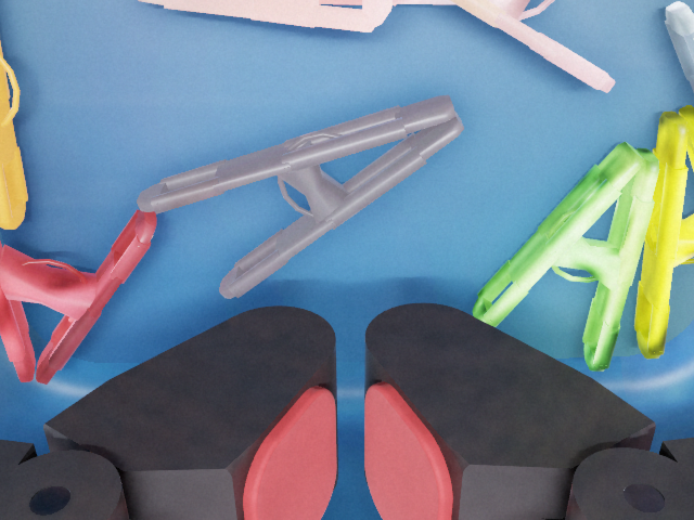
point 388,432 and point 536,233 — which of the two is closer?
point 388,432

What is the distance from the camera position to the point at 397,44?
6.63 inches

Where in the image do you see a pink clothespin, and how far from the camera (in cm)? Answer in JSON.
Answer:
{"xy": [549, 48], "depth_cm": 15.0}

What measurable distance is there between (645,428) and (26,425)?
0.16 m

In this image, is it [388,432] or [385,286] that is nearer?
[388,432]

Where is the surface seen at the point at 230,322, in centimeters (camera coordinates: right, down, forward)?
(-2.5, 1.3, 15.9)

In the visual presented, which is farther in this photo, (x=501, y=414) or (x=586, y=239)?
(x=586, y=239)

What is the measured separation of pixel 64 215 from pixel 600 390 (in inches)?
5.21

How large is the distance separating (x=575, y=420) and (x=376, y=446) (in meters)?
0.04

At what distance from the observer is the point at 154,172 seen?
183 millimetres

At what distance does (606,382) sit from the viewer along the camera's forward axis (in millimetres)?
216

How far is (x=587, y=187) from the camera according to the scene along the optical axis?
17.9cm

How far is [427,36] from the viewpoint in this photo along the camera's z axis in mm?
167

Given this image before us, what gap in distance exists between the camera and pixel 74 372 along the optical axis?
8.41 inches

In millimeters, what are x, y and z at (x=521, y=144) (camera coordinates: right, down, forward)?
(42, -28, 180)

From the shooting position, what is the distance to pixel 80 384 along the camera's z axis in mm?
215

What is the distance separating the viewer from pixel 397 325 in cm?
15.7

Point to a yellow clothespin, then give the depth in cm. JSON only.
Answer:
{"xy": [666, 247], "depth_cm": 17.8}

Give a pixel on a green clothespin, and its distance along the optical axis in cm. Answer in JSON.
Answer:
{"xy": [626, 179], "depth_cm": 17.0}

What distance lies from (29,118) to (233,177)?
0.169 ft
